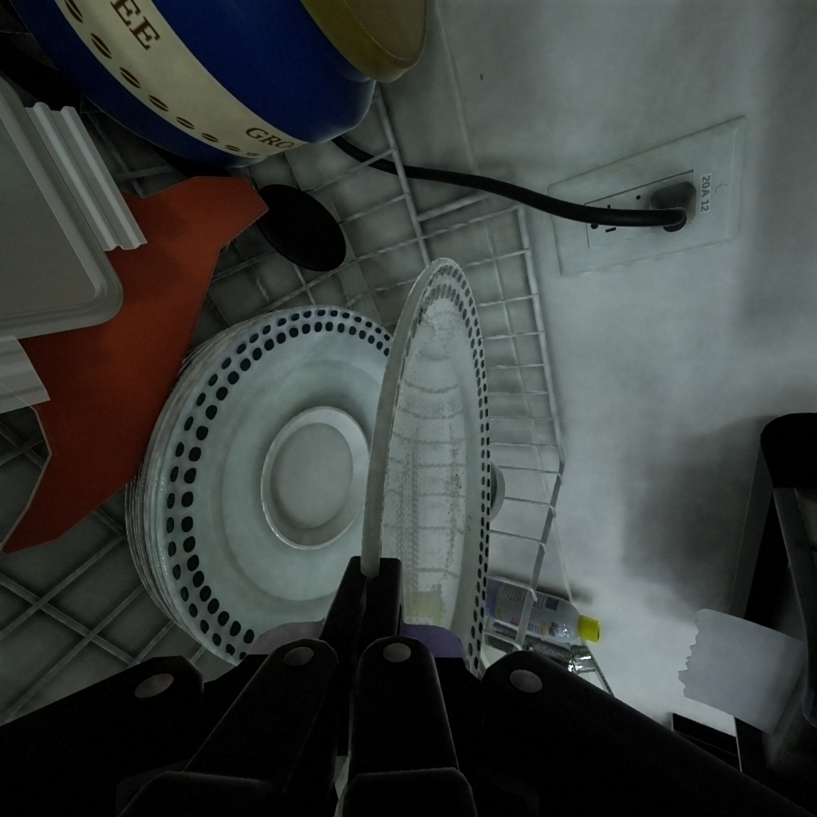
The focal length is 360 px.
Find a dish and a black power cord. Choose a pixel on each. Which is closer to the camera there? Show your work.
Dish: pixel (294, 491), depth ~ 25.7 cm
Black power cord: pixel (452, 177), depth ~ 28.3 cm
Comparison: 25.7 < 28.3
Closer to the camera: dish
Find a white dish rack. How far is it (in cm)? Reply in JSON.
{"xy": [519, 206], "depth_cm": 28.1}
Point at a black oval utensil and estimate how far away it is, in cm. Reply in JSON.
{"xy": [318, 246], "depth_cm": 32.1}
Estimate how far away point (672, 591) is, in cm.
49.8
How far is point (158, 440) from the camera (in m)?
0.188
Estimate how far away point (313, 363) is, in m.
0.271
